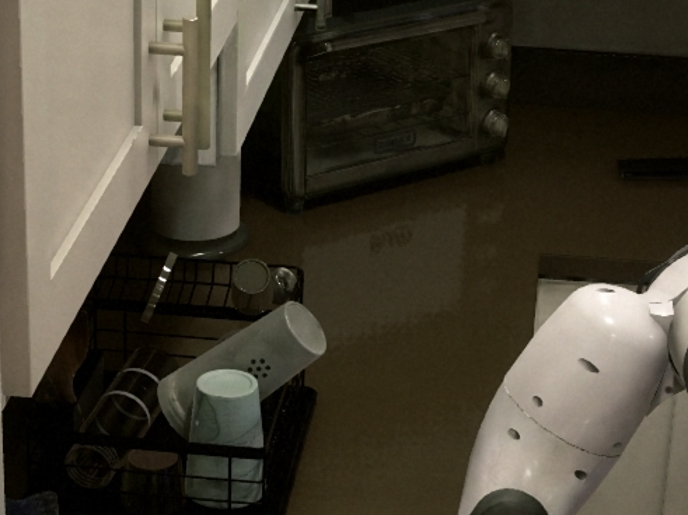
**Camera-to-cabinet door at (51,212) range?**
about 1.39 metres

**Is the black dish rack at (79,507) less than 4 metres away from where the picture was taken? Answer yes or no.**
yes

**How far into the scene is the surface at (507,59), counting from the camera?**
about 3.32 metres

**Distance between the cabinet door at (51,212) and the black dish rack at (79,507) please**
about 1.04 metres

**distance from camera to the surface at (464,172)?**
about 3.38 metres

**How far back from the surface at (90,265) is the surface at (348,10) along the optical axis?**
about 1.74 metres

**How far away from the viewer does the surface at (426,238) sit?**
about 3.13 metres

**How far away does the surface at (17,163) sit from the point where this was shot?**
about 1.29 metres

